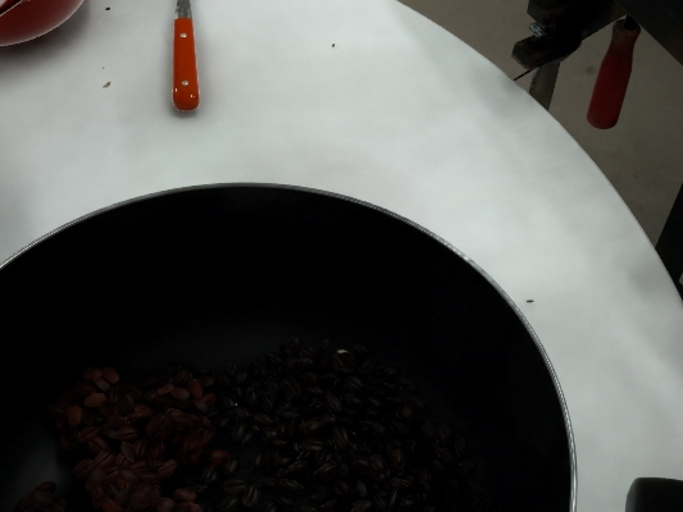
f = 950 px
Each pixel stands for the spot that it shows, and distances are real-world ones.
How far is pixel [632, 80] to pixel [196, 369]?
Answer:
149.9 centimeters
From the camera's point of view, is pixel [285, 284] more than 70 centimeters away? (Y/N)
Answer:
N
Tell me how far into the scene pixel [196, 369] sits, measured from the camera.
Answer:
46.7 centimeters
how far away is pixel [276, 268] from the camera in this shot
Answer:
45.0 centimeters
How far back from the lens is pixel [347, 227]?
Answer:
41.9 centimeters
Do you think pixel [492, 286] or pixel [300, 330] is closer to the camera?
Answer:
Pixel [492, 286]
